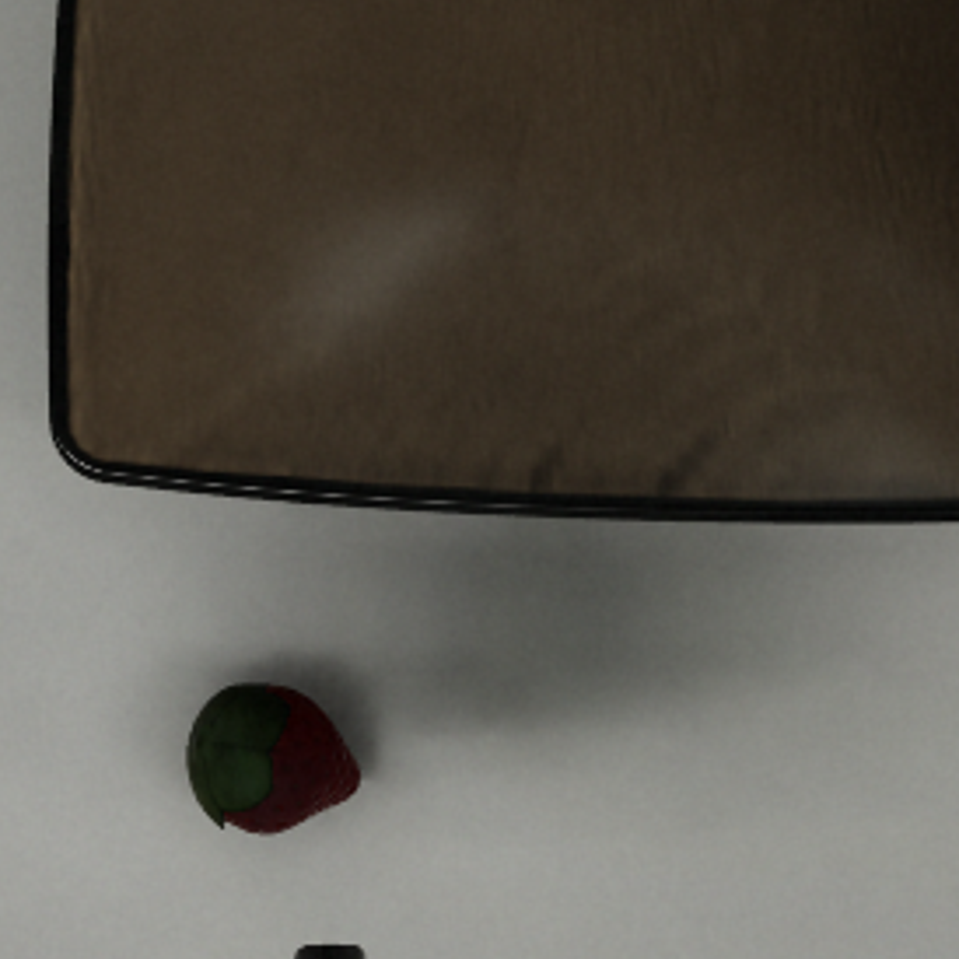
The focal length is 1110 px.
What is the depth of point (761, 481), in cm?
18.4
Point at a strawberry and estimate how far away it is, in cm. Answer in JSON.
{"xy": [264, 761], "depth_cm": 21.4}
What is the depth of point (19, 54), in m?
0.228
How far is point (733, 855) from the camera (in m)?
0.250
